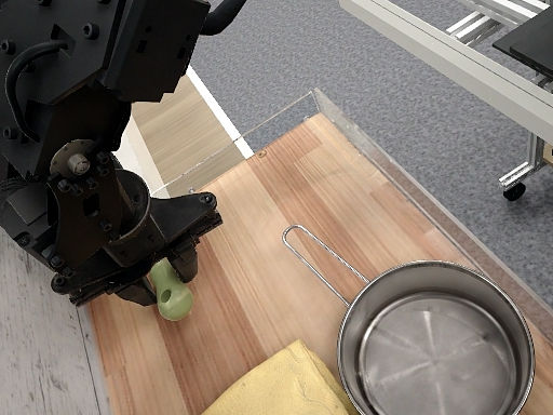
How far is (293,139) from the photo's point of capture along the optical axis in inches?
16.49

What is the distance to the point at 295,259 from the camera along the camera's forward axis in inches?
13.67

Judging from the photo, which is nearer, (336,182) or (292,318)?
(292,318)

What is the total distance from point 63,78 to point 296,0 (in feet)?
5.578

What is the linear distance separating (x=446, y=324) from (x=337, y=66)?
122.6 cm

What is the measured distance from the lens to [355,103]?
1.294 meters

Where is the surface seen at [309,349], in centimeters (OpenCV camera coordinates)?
(2.0, 8.8, 30.1)

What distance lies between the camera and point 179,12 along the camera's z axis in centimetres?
13.8

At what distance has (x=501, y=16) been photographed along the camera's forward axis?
0.433 m

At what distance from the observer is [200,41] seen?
5.769 feet

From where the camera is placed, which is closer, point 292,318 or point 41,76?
point 41,76

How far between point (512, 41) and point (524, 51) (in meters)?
0.021

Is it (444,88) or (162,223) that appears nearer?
(162,223)

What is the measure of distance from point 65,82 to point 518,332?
0.238 metres

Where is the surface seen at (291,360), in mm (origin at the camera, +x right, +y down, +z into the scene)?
(9, 93, 294)

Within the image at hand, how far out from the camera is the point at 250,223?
0.382 metres

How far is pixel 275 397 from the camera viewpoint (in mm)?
285
